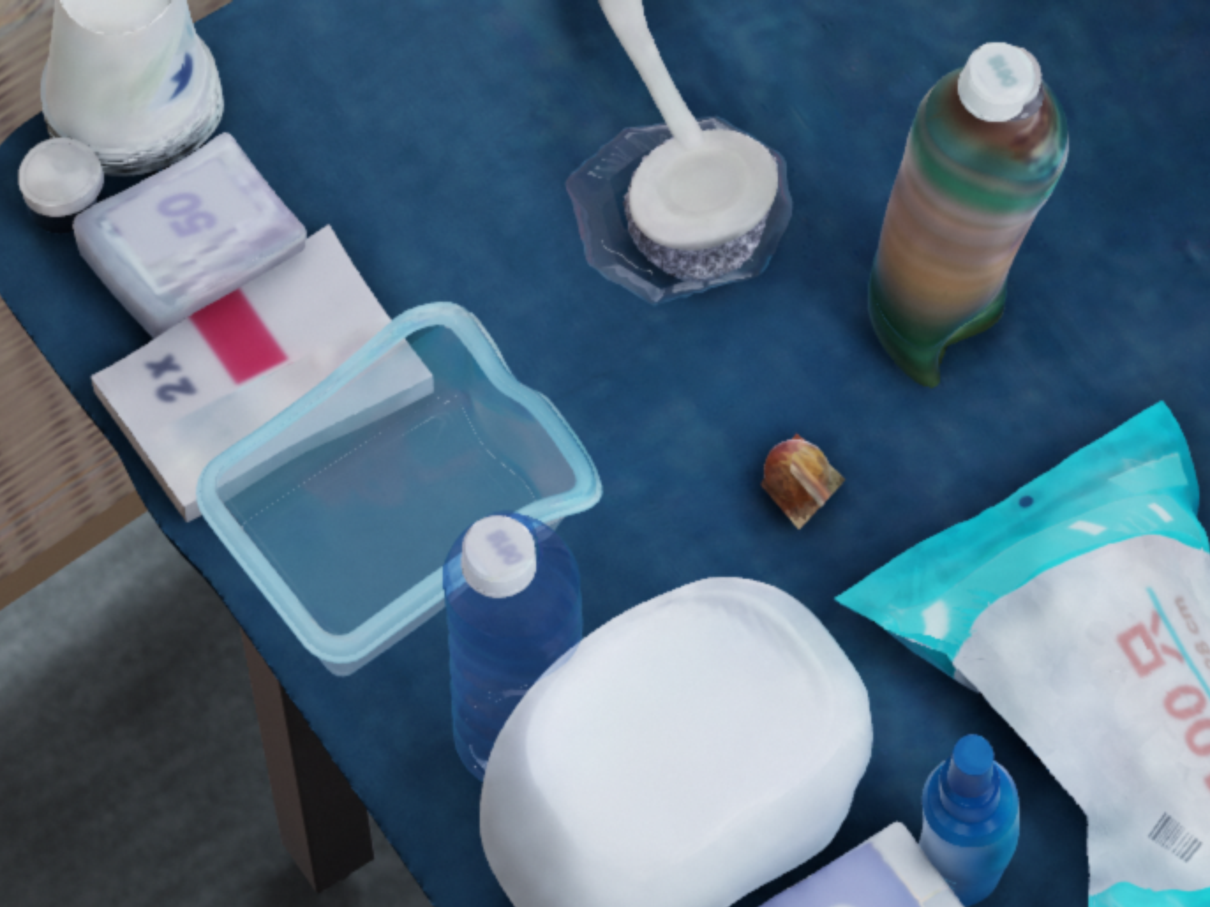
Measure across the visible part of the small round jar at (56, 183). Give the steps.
True size ≈ 4.3 cm
Edges: (30, 217), (88, 146)
Apparent size = √((88 - 30)² + (217 - 146)²) = 92 px
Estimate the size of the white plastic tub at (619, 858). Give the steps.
True size ≈ 17.3 cm
Edges: (495, 876), (844, 653)
Apparent size = √((844 - 495)² + (876 - 653)²) = 414 px
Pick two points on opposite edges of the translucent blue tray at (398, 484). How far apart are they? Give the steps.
True size ≈ 14.8 cm
Edges: (261, 591), (526, 386)
Apparent size = √((526 - 261)² + (591 - 386)²) = 335 px
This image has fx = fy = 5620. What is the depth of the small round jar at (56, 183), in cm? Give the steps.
Depth = focal length · true size / apparent size = 5620 · 4.3 / 92 = 262.7 cm
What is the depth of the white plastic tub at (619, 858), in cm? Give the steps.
Depth = focal length · true size / apparent size = 5620 · 17.3 / 414 = 234.8 cm
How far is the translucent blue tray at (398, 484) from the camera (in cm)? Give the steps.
Depth = focal length · true size / apparent size = 5620 · 14.8 / 335 = 248.3 cm
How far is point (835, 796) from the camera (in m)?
2.343
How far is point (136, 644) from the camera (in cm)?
328.2
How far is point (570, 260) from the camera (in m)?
2.532
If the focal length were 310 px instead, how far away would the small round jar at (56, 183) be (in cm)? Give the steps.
Depth = focal length · true size / apparent size = 310 · 4.3 / 92 = 14.5 cm
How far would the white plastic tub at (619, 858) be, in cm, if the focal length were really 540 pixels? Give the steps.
Depth = focal length · true size / apparent size = 540 · 17.3 / 414 = 22.6 cm
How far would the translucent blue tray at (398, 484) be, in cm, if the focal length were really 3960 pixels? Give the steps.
Depth = focal length · true size / apparent size = 3960 · 14.8 / 335 = 174.9 cm
